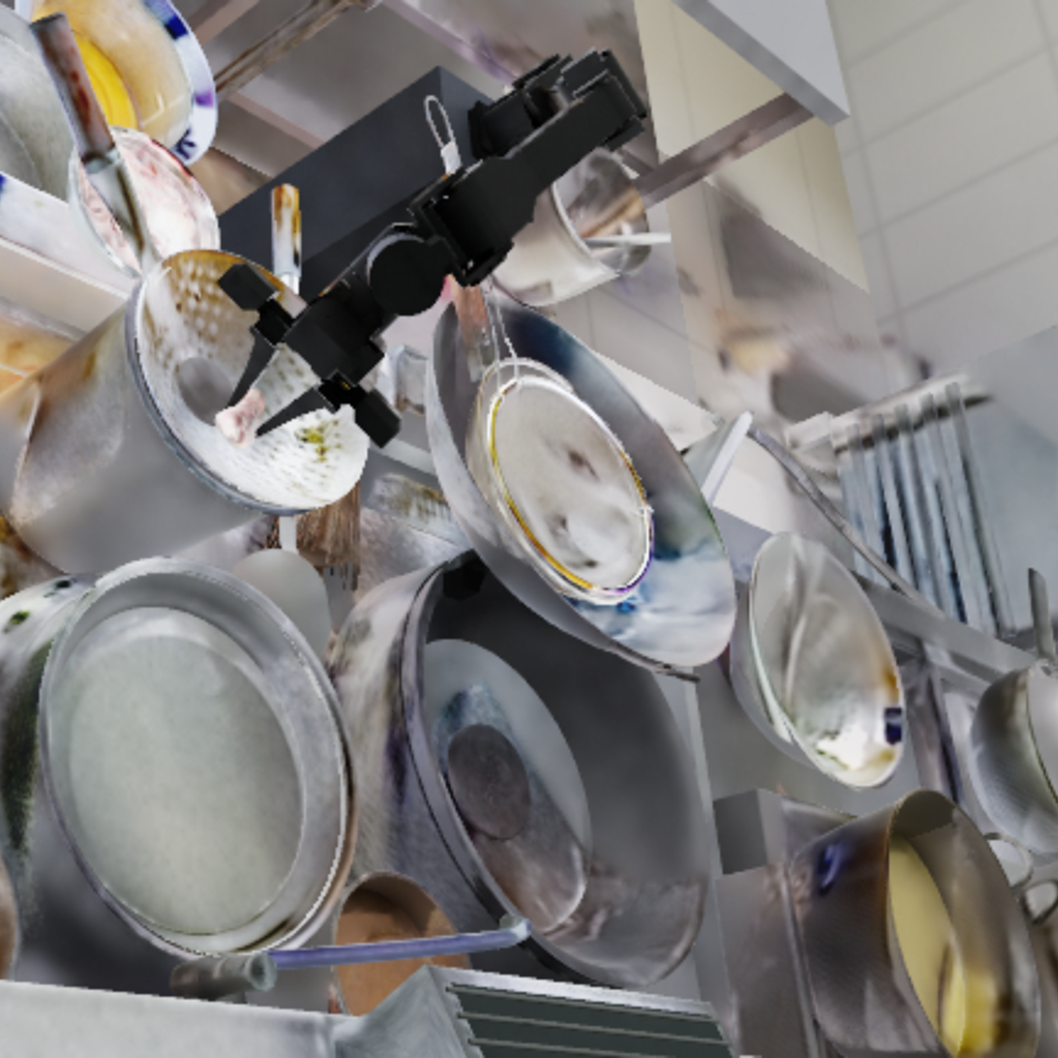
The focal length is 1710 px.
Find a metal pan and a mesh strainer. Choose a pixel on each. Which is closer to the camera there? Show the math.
Metal pan: at (841, 655), depth ≈ 235.9 cm
Mesh strainer: at (586, 517), depth ≈ 180.8 cm
Comparison: 180.8 < 235.9
Closer to the camera: mesh strainer
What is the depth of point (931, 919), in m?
2.013
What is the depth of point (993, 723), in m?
2.627
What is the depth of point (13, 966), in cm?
114.6
